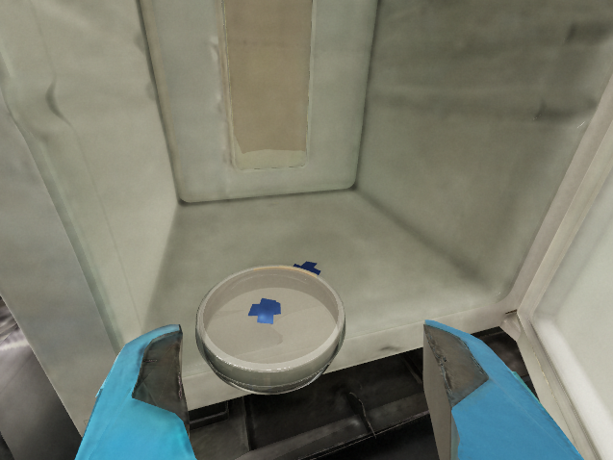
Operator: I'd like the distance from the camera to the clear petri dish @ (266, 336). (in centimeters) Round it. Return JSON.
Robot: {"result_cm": 16}
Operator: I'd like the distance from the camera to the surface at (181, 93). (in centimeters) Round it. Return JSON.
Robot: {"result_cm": 32}
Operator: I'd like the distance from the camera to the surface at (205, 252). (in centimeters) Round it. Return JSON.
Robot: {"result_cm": 27}
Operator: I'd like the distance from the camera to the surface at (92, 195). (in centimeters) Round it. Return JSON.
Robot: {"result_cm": 13}
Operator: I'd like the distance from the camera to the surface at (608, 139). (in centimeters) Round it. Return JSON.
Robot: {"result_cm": 17}
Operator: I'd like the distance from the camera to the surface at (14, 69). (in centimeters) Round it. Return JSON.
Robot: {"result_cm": 9}
